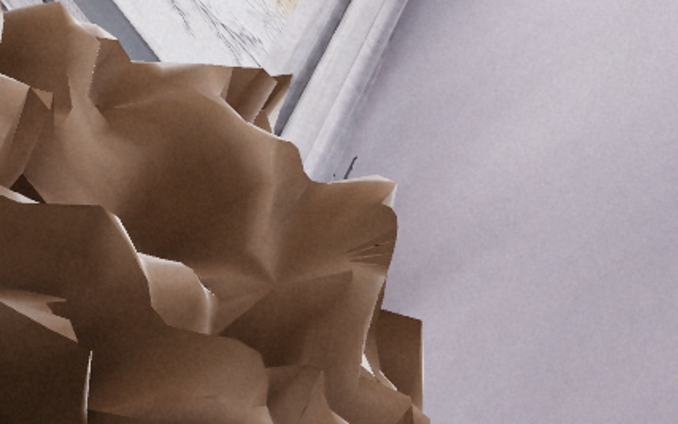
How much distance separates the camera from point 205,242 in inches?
21.35

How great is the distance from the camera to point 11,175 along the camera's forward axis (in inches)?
20.79

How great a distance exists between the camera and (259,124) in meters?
0.581

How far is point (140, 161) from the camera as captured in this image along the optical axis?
1.774ft

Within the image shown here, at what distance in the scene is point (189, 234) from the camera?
54.2 centimetres

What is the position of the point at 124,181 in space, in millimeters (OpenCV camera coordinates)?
(-29, -4, 540)

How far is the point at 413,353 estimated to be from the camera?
587mm

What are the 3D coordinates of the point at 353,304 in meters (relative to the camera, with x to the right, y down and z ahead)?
(0.002, 0.013, 0.545)

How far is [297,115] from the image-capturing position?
1.125 m

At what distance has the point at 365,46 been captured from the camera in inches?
51.13

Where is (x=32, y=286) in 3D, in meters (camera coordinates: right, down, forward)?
(-0.039, 0.010, 0.508)

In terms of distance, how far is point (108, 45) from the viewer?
1.842 ft
